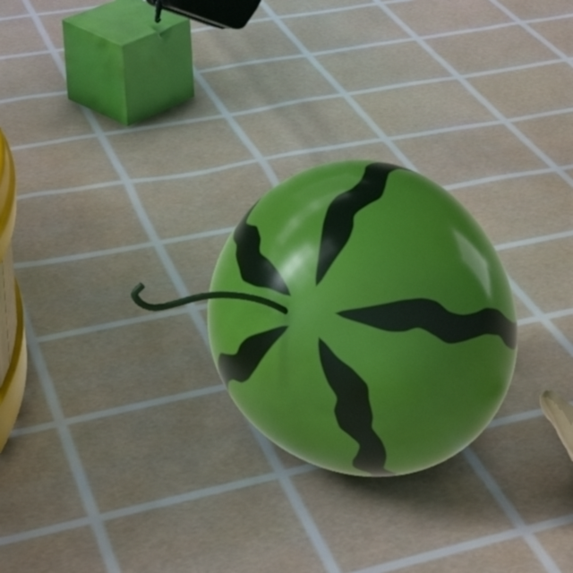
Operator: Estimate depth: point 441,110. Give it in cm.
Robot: 52.0 centimetres
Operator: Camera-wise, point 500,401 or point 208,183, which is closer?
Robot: point 500,401
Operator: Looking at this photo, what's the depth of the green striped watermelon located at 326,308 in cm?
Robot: 30.7 centimetres
